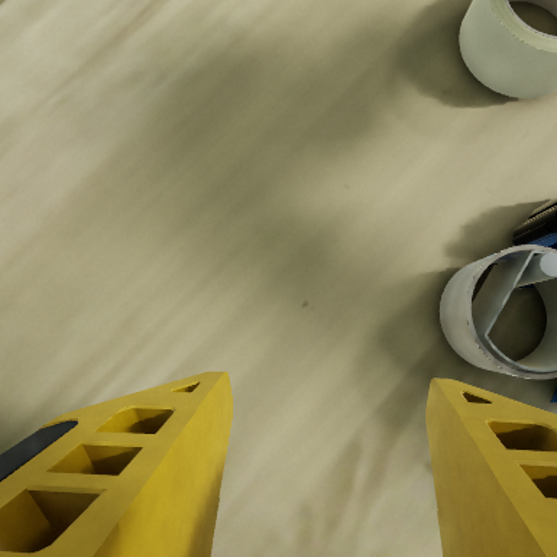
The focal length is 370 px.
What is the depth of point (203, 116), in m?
0.305
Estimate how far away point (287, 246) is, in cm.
28.8
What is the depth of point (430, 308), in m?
0.280
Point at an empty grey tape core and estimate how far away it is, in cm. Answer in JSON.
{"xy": [459, 319], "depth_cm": 24.1}
